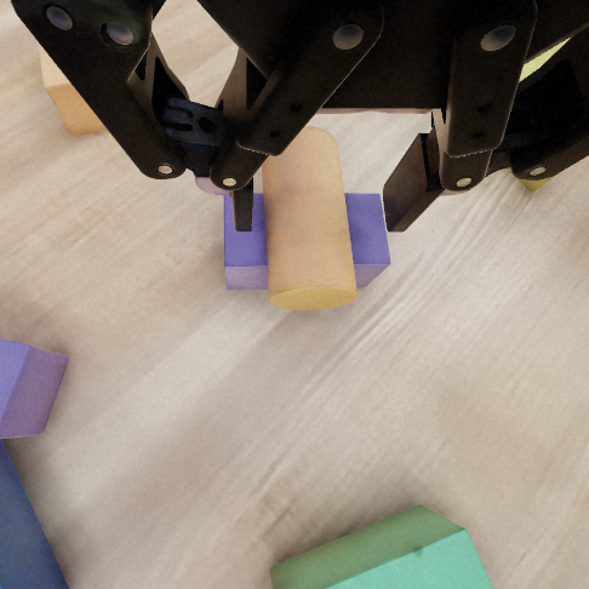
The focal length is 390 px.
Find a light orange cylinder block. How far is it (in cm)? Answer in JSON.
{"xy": [304, 278], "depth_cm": 15.2}
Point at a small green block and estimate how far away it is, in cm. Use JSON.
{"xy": [366, 565], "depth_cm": 14.2}
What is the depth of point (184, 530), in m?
0.174
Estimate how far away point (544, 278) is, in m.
0.218
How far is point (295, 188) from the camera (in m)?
0.165
